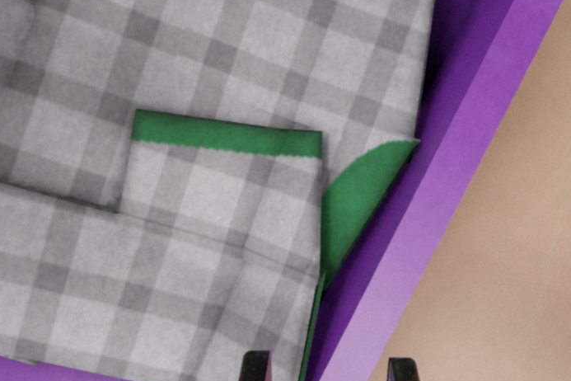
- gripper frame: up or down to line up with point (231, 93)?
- Up
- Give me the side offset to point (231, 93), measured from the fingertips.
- Left: 5.1 cm
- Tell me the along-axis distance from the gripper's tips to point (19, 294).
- About 12.2 cm
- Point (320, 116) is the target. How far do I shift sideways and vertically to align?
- Left: 0.6 cm, up: 3.3 cm
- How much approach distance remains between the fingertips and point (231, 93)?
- About 17.4 cm
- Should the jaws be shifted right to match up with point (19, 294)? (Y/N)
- N
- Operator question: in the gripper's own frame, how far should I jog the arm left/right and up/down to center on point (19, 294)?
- Left: 14.9 cm, down: 4.1 cm
